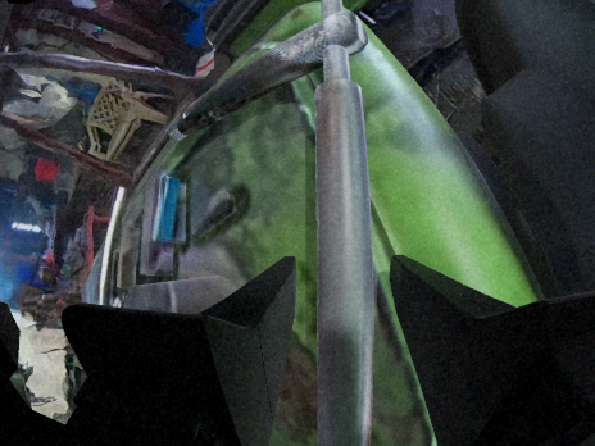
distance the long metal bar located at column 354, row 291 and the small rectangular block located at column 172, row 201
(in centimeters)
15.7 cm
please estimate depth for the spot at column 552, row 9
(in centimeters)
8.6 cm
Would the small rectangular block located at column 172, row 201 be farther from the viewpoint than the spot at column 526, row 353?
yes
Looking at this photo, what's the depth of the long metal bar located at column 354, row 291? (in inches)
3.8 in
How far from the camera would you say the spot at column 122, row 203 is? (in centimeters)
31.1 cm
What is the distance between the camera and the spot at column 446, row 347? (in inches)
2.5 in
